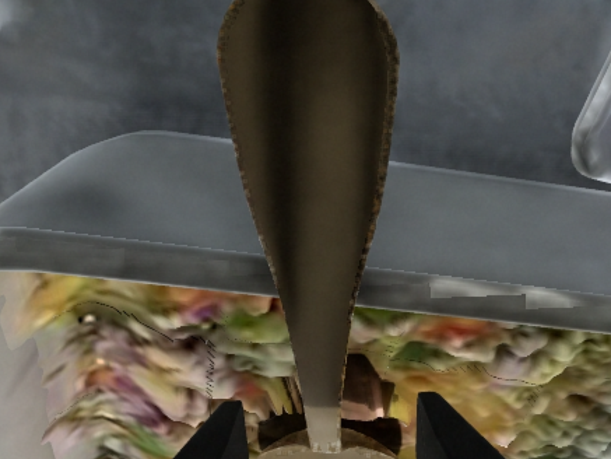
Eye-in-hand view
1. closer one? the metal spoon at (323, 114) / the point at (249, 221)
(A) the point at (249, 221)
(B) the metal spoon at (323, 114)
(B)
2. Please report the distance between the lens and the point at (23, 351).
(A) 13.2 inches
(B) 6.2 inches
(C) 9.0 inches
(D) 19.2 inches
(B)
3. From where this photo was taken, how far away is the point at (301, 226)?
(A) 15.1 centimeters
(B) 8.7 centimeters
(B)
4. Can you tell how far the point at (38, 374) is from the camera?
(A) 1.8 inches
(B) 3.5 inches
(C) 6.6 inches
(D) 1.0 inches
(C)
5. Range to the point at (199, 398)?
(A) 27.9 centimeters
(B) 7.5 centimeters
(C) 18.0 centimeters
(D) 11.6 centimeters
(C)
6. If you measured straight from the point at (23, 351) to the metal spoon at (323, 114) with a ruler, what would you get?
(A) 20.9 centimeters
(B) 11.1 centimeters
(B)
